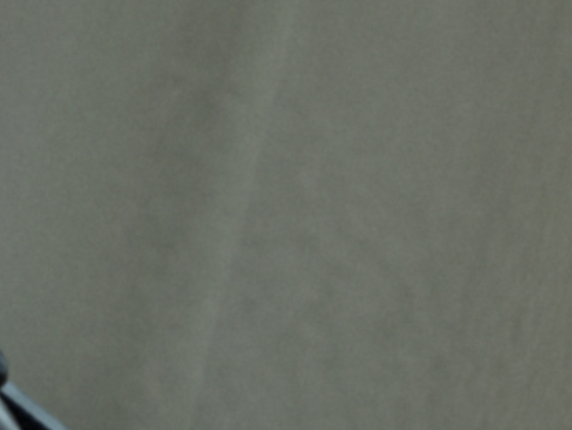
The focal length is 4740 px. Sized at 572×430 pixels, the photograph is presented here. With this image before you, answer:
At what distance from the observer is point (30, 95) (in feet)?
1.353

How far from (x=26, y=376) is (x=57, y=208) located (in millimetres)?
16

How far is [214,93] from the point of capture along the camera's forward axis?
40.5 centimetres

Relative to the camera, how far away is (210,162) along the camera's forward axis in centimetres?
40.6

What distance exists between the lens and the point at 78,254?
415mm

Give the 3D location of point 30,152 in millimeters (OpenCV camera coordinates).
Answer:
(-22, -5, 414)

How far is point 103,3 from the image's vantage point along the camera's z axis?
0.407 m

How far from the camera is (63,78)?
41.1 cm

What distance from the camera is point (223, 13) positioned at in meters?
0.402

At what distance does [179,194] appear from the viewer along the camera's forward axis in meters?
0.408

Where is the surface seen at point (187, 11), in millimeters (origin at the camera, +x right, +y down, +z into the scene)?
(-8, -17, 404)

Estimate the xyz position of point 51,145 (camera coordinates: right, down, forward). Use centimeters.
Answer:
(-2.0, -0.6, 41.3)

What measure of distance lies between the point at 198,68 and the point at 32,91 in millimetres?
16

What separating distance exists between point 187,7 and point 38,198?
0.077 feet

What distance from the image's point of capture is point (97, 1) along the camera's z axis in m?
0.407
